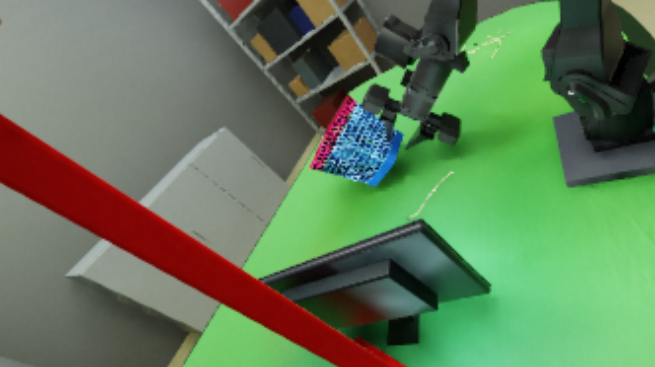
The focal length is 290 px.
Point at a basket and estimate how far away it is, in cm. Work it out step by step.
Location: (377, 160)
Opposite edges: (326, 130), (390, 169)
Size in pixels = √((390 − 326)² + (169 − 130)²) = 75 px
True size ≈ 14.8 cm
Depth = focal length × true size / size in pixels = 290 × 14.8 / 75 = 57.2 cm
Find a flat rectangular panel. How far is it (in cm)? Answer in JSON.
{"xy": [429, 279], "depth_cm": 31.6}
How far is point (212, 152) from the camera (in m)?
2.095
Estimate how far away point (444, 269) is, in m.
0.298
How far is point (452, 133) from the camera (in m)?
0.524
